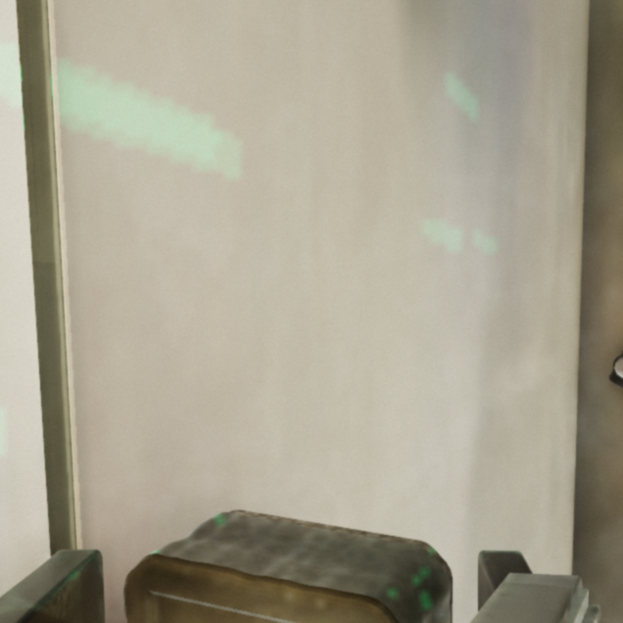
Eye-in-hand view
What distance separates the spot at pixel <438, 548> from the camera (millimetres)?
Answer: 433 mm
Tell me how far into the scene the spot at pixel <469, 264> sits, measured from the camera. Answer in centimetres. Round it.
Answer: 47 cm
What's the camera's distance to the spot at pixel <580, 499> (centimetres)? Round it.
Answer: 102 cm
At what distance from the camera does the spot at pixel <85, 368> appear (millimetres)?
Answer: 175 mm
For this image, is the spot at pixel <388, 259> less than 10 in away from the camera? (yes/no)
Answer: No
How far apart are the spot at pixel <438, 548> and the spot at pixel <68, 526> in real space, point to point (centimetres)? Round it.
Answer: 29 cm
